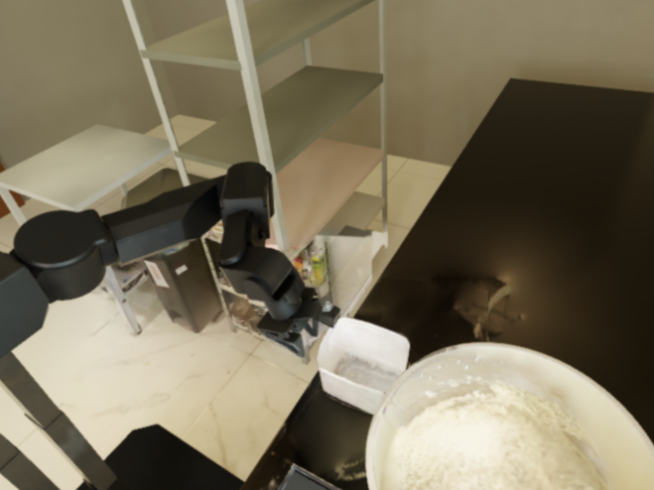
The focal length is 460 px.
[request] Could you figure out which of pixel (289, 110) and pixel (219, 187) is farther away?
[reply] Pixel (289, 110).
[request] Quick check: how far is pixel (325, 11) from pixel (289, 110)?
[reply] 0.39m.
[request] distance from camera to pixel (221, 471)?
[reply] 1.52m.
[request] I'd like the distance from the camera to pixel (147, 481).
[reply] 1.52m.
